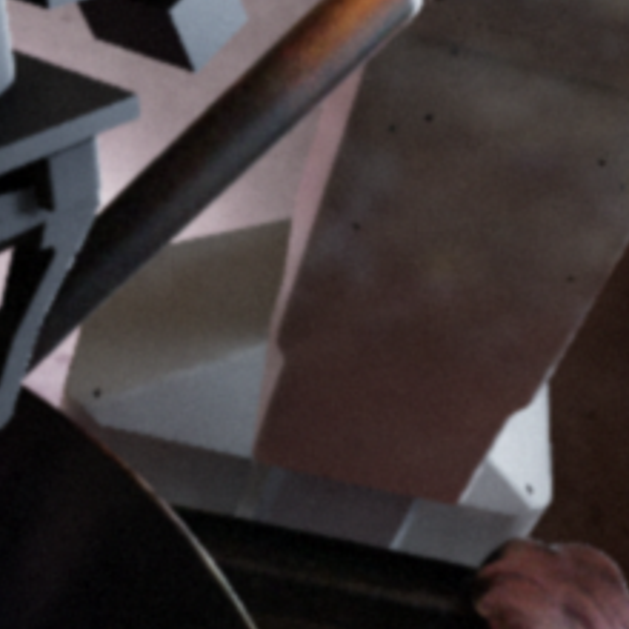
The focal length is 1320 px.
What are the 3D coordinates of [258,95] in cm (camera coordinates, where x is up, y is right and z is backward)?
(6.9, -1.8, -42.5)

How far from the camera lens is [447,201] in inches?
30.51

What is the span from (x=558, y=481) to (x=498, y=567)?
1.145m

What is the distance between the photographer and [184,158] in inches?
16.15

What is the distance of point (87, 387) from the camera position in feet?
4.029

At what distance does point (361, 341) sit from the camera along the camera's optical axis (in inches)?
34.09

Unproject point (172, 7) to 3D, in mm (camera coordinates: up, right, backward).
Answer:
(82, -38, -362)

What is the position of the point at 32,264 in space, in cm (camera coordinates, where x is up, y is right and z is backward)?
(1.3, -7.4, -35.2)

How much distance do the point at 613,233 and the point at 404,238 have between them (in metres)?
0.123

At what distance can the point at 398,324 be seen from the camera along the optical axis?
0.852 m

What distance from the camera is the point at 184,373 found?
3.935ft

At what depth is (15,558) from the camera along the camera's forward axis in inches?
17.62

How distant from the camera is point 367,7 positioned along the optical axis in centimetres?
44.8

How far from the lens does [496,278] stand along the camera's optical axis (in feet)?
2.675
